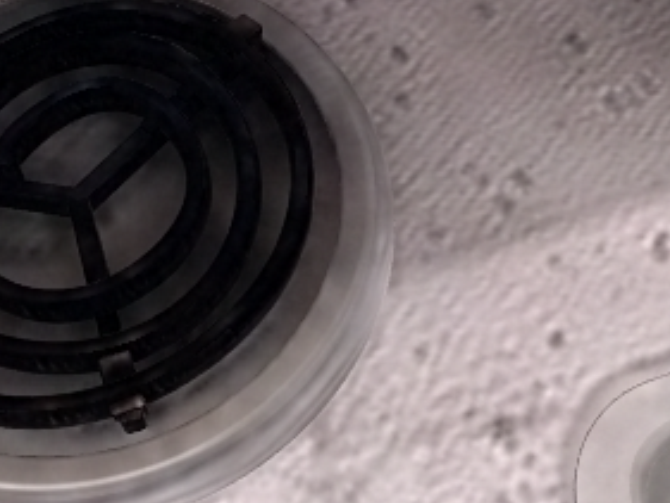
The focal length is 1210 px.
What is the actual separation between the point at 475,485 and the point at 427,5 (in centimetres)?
11.8

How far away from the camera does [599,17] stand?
288mm

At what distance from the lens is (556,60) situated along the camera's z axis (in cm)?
28.3

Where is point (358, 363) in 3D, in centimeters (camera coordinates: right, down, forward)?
(0.5, 2.3, 24.9)

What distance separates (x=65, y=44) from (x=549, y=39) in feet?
0.369

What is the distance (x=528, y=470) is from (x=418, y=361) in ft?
0.101

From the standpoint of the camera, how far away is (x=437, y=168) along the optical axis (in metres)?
0.270

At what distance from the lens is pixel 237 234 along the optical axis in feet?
0.791

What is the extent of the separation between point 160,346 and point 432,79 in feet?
0.305

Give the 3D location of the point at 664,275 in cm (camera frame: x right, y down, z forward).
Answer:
(7.0, 0.5, 25.7)

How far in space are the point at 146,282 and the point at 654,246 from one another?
108mm

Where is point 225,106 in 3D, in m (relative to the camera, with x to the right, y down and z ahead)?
(-0.023, -0.031, 0.255)

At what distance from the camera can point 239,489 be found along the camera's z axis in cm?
23.7

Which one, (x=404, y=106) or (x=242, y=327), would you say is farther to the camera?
(x=404, y=106)

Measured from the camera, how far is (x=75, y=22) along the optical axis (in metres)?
0.268

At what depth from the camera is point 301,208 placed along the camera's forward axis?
24.4 cm

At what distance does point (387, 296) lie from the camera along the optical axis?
25.5 centimetres

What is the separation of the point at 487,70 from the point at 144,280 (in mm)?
98

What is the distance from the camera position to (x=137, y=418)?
0.757 ft
